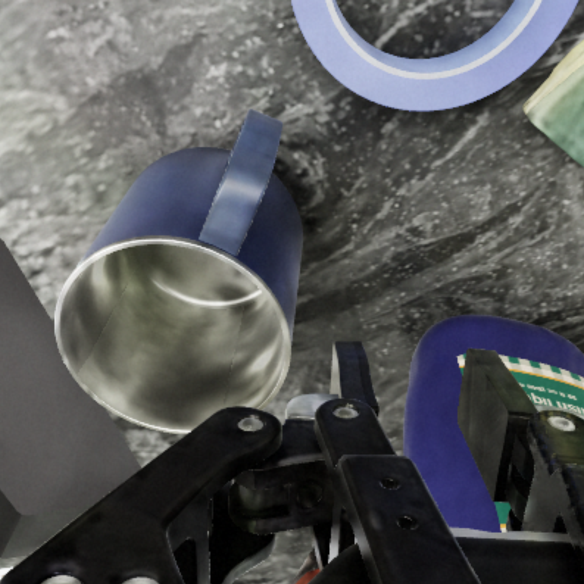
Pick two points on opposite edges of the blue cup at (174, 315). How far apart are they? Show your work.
Physical size ≈ 12.1 cm
Edges: (162, 430), (193, 147)
Size in pixels = √((193 - 162)² + (430 - 147)²) = 285 px
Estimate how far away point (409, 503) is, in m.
0.092
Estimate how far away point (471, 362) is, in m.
0.164
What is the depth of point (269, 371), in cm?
26.2
